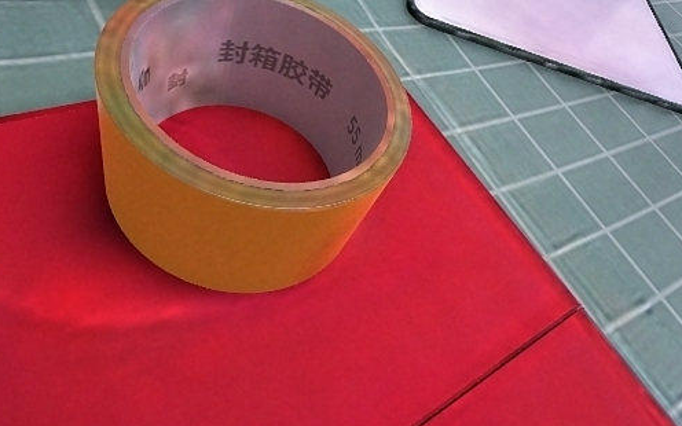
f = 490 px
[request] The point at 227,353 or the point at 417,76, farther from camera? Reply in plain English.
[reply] That would be the point at 417,76.
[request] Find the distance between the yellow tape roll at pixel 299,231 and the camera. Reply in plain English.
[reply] It's 13.3 centimeters away.
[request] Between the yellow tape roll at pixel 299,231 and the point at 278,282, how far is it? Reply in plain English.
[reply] Roughly 3.4 centimeters in a straight line.
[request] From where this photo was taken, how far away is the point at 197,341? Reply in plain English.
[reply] It's 14.9 centimeters away.
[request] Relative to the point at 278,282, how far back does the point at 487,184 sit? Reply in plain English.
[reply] I'd say 8.0 centimeters.
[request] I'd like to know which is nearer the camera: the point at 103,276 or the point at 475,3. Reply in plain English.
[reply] Looks like the point at 103,276.
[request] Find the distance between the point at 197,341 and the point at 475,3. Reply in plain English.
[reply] Roughly 28.2 centimeters in a straight line.
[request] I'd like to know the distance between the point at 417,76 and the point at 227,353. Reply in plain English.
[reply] About 18.5 centimeters, straight-line.
